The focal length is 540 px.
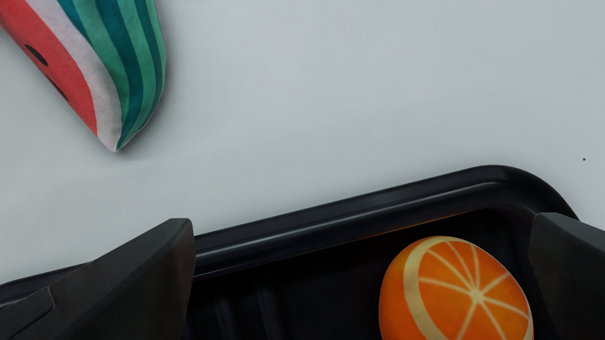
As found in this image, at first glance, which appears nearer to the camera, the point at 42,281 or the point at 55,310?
the point at 55,310

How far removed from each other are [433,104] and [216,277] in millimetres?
116

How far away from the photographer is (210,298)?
0.707 ft

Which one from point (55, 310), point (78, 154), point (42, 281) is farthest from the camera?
point (78, 154)

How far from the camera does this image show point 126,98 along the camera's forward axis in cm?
18.9

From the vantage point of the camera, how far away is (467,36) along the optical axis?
0.759 feet

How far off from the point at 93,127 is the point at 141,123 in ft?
0.06

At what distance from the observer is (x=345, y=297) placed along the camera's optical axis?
0.723 ft

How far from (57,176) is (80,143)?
16mm

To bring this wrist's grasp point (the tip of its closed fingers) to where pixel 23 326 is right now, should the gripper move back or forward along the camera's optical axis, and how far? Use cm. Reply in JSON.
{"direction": "back", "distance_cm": 4.5}

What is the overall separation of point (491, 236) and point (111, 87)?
0.16 meters

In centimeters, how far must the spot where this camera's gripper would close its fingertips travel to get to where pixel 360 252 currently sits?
11.5

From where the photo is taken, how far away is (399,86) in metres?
0.23

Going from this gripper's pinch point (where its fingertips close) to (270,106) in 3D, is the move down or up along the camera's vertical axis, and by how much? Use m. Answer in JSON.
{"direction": "up", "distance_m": 0.041}

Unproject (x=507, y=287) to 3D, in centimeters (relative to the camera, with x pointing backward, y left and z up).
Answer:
(-18.6, -7.1, -4.1)

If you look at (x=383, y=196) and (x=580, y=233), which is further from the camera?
(x=383, y=196)

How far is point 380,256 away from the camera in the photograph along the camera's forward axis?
0.729 ft

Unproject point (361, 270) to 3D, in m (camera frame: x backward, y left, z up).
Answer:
(-0.221, -0.024, -0.041)

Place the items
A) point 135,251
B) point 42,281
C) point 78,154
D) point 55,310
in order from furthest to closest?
point 78,154 → point 42,281 → point 135,251 → point 55,310

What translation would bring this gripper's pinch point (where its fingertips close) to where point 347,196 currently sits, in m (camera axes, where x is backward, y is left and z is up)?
(-0.115, -0.007, 0.003)

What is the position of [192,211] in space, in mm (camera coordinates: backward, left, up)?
(-218, 45, -17)

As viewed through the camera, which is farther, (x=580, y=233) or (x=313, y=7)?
(x=313, y=7)

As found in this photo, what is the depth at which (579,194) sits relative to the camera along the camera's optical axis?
23.3 cm

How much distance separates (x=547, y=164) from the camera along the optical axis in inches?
9.14

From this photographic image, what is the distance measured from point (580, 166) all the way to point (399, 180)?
0.265 ft

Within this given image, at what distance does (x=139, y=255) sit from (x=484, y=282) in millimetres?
135

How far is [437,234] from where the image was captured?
0.23 m
